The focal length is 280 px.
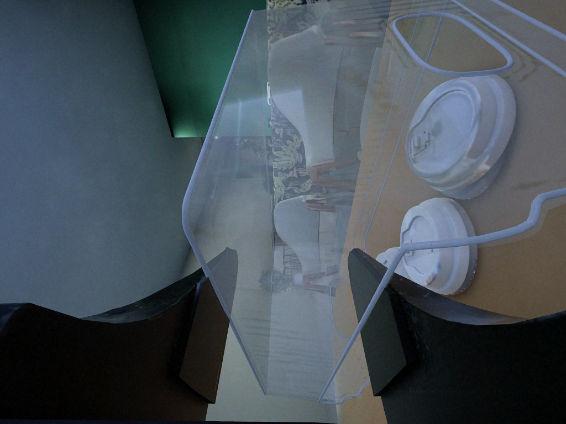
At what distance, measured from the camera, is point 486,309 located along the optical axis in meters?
0.19

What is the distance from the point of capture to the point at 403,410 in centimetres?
8.8

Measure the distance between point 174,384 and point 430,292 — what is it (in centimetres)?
8.1

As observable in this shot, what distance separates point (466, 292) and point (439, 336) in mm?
182

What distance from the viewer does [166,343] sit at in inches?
2.90

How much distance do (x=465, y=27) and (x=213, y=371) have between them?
0.904 feet

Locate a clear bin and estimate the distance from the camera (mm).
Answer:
[316, 97], 110 mm

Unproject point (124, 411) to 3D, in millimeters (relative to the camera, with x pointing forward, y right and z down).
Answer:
(56, -32, 40)

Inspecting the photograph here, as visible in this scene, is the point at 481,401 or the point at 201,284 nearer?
the point at 481,401

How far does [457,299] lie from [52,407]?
0.830 ft

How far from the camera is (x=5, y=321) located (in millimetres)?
33

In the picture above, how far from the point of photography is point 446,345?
0.06 metres

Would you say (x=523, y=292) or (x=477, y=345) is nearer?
(x=477, y=345)

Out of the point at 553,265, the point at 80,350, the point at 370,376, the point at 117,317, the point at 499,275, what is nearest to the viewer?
the point at 80,350

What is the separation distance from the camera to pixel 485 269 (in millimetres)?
190

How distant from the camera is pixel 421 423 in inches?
2.99

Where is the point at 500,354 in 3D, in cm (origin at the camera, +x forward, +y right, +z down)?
(4.5, 3.6, 2.3)

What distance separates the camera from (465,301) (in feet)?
0.69
